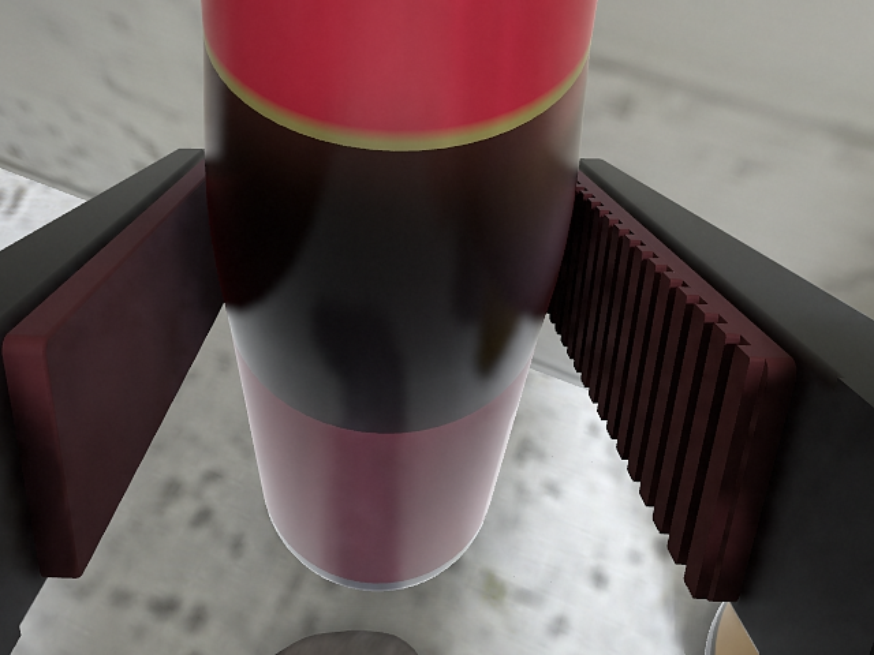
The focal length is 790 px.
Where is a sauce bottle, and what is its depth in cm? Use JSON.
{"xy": [456, 138], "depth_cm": 7.2}
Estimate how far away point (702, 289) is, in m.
0.067
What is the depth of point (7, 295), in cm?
6.0
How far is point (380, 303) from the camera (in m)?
0.087
